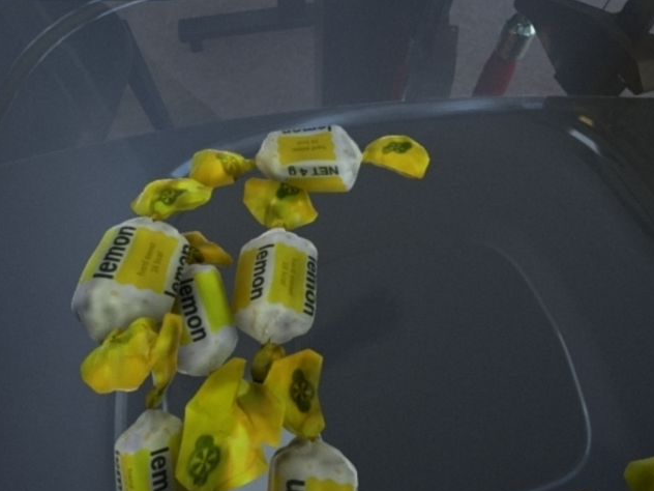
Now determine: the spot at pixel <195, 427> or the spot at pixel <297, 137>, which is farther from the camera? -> The spot at pixel <297, 137>.
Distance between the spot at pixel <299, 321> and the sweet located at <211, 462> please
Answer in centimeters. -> 2.9 cm.
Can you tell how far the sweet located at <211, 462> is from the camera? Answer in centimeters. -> 6.4 cm.
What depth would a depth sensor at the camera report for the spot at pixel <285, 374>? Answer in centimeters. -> 7.7 cm.
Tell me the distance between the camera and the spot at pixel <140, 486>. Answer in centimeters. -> 6.5 cm.
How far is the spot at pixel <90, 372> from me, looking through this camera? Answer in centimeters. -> 6.4 cm.
